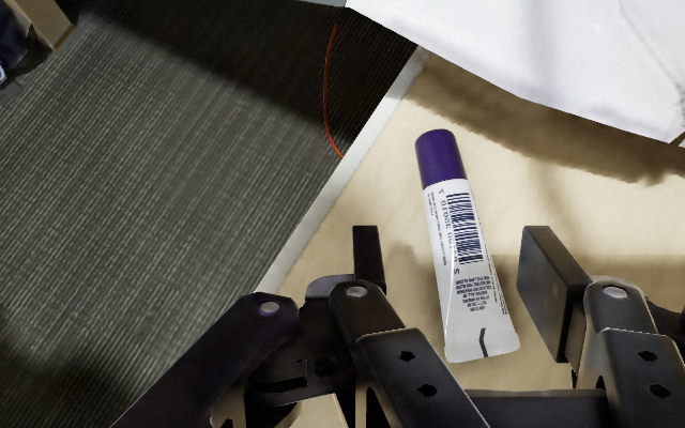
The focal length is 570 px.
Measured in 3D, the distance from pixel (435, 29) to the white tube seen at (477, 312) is 0.097 m.
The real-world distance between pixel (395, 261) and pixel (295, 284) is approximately 0.038 m.
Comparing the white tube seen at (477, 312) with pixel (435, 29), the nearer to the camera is pixel (435, 29).
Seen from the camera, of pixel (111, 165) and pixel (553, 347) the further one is pixel (111, 165).
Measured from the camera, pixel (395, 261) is 0.214 m away.
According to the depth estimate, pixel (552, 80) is 0.155 m from the camera.
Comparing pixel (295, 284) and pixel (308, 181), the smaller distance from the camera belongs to pixel (295, 284).
